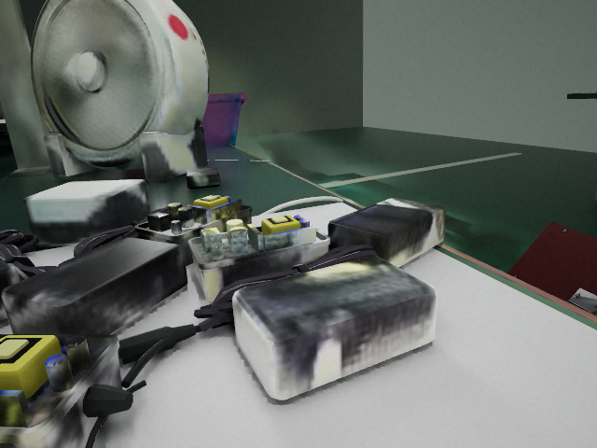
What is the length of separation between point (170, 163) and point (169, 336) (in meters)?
0.36

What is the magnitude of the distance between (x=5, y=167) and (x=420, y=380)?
2.619 ft

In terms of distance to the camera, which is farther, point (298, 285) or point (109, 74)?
point (109, 74)

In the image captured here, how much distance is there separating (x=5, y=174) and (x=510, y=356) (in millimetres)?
731

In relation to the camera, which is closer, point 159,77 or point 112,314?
point 112,314

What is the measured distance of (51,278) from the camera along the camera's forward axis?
6.75 inches

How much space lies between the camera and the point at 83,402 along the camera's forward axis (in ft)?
0.37

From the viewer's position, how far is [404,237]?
0.22m

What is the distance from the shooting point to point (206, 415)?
126mm

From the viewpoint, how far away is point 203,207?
9.97 inches

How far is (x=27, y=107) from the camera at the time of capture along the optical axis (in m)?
0.60

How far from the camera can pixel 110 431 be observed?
0.12 meters

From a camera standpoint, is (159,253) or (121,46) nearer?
(159,253)

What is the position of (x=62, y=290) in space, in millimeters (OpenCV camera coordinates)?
(-94, 26, 160)

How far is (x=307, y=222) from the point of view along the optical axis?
0.722 ft

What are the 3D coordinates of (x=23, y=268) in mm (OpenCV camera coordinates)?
(-140, 23, 205)

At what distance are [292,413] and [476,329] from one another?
0.09m
